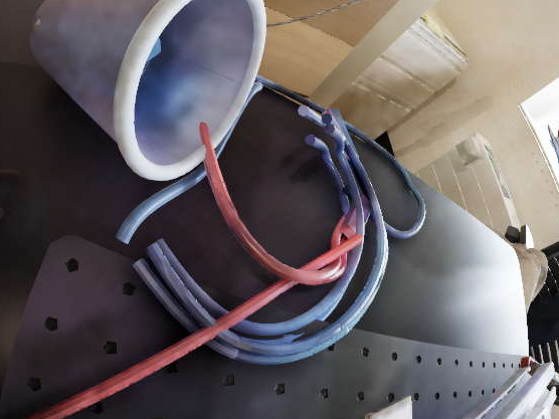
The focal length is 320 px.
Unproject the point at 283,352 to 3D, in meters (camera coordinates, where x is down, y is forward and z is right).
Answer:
(0.060, 0.125, 0.002)

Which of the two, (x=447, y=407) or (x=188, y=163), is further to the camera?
(x=447, y=407)

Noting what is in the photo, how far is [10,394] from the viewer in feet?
0.24

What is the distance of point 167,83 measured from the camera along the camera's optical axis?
154mm

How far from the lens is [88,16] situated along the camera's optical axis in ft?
0.28

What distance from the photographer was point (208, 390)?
0.377 ft

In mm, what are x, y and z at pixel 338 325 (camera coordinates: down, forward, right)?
(55, 143, 28)

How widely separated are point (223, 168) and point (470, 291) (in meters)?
0.26

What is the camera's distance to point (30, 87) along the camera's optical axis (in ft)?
0.43

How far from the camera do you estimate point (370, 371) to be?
158mm

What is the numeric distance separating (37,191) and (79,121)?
46 millimetres

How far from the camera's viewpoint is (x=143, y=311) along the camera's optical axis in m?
0.12

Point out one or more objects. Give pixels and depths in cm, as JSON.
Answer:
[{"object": "cup", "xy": [178, 86], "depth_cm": 15.4}, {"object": "cable hank", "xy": [399, 166], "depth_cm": 26.8}]

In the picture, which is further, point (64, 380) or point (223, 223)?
point (223, 223)

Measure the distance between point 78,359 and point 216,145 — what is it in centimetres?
11.5

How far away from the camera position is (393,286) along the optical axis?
8.29 inches

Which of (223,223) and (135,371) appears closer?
(135,371)

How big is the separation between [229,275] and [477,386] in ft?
0.74
